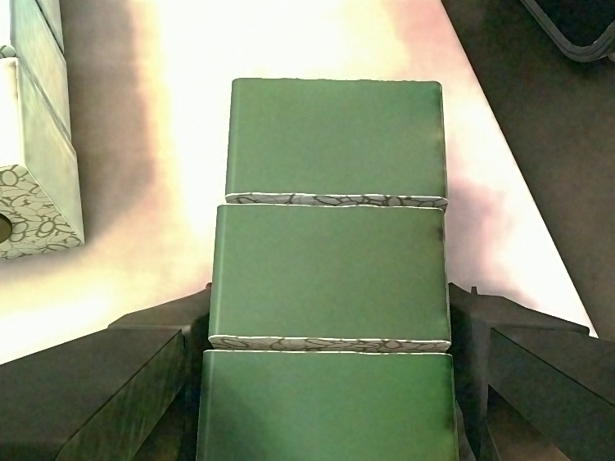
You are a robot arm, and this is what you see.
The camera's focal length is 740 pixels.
Prompt: For my depth test, please say which of the surface at (133, 239) and the surface at (36, 173) is the farther object.
Response: surface at (133, 239)

Prompt: Depth estimate for the surface at (329, 321), please. Answer in centimetres. Leave out the unit.
Response: 10.6

Prompt: What's the depth to the surface at (109, 185) in centimetres? Leave out the unit.
Response: 15.4

